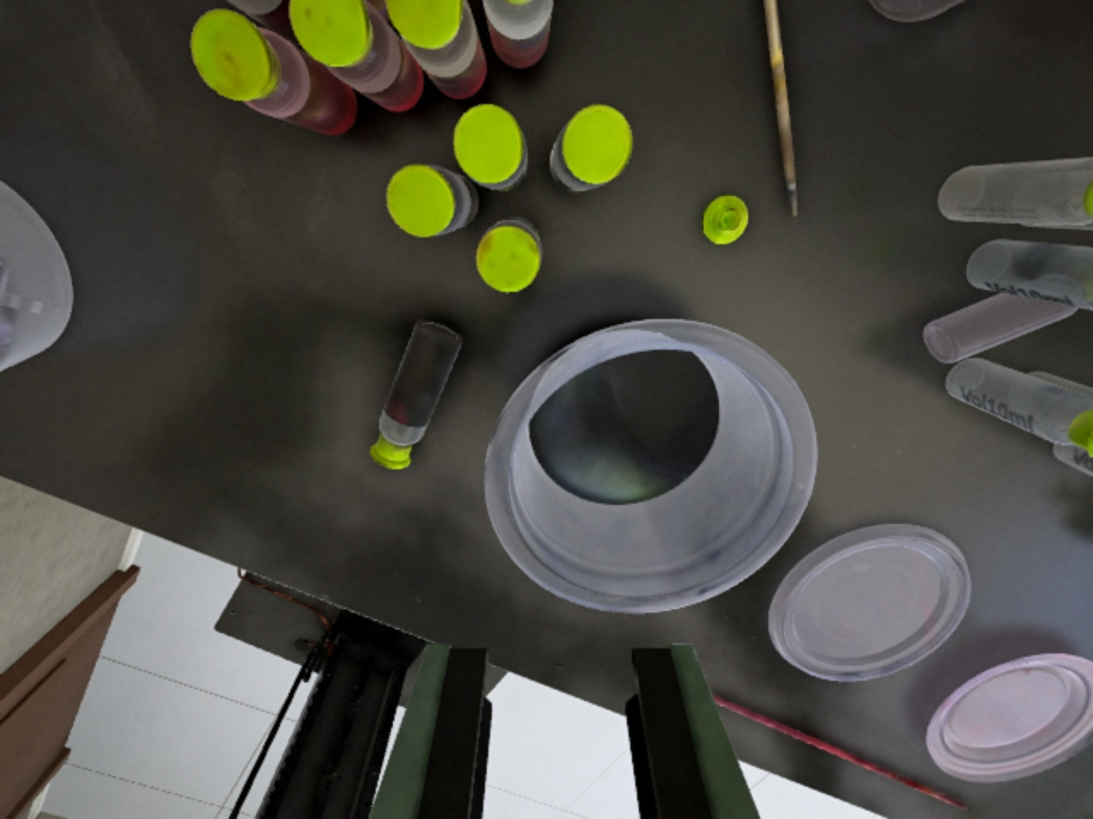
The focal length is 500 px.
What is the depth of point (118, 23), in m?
0.154
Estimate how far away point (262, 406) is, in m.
0.204
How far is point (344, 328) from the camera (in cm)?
19.2
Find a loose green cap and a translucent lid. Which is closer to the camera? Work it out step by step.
Loose green cap: at (719, 227), depth ≈ 17.6 cm
Translucent lid: at (824, 615), depth ≈ 25.8 cm
Comparison: 17.6 < 25.8
Closer to the camera: loose green cap
